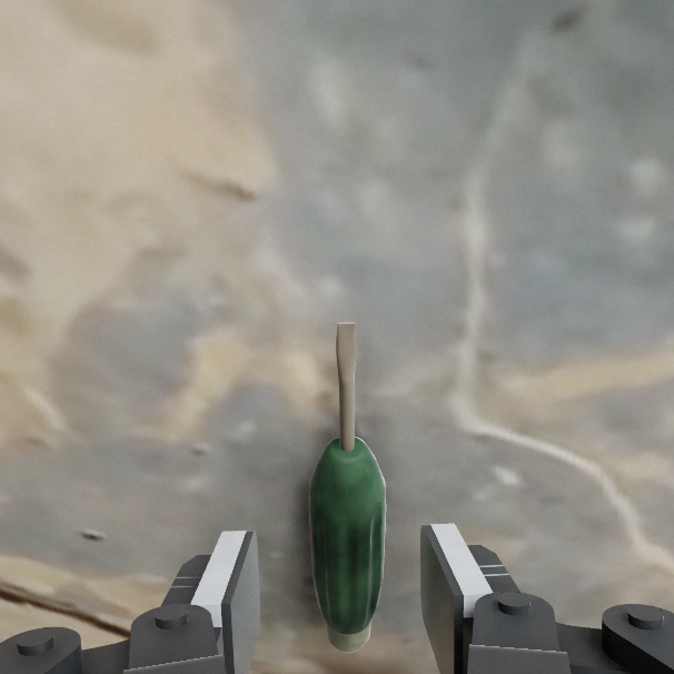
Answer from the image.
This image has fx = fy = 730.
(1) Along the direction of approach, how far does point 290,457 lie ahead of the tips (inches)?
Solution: 0.3 inches.
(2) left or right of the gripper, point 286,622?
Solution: Left.
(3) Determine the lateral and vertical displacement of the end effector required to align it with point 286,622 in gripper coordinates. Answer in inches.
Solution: 0.5 inches left / 1.2 inches down.
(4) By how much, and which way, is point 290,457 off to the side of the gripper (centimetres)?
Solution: 1.0 centimetres left.
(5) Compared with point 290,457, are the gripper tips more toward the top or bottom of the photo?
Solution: Bottom.
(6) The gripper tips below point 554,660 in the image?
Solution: No.
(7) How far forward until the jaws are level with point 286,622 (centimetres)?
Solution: 4.0 centimetres.
